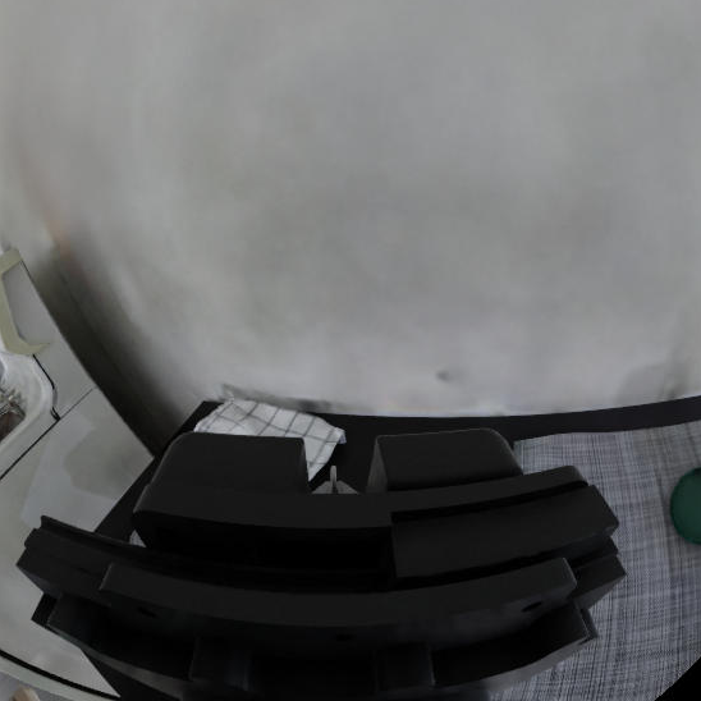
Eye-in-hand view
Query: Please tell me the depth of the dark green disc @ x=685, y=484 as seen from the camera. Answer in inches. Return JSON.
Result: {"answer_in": 9.2}
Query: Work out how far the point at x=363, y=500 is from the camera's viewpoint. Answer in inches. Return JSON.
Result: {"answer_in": 1.5}
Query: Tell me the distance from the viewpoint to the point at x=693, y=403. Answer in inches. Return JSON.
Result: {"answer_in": 11.5}
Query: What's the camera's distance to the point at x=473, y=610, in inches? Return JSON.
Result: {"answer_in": 1.0}
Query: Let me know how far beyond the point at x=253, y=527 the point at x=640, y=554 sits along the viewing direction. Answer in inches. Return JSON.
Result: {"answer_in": 7.1}
